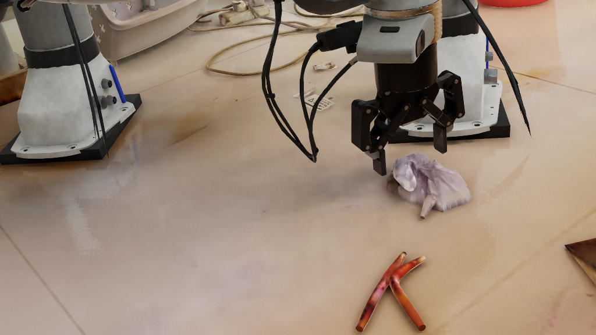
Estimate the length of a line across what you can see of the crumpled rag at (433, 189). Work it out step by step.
True size ~ 9.6 cm
Opposite edges: (396, 159), (454, 207)
Apparent size = sqrt((454 - 396)**2 + (207 - 159)**2) = 75 px
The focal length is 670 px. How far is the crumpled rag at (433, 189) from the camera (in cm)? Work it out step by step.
Depth = focal length * true size / apparent size = 670 * 9.6 / 75 = 85.8 cm
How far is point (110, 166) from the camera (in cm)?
102.1
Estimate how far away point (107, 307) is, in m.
0.737
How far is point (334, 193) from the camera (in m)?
0.878
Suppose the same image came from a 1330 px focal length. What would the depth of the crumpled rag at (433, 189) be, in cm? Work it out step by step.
Depth = focal length * true size / apparent size = 1330 * 9.6 / 75 = 170.2 cm
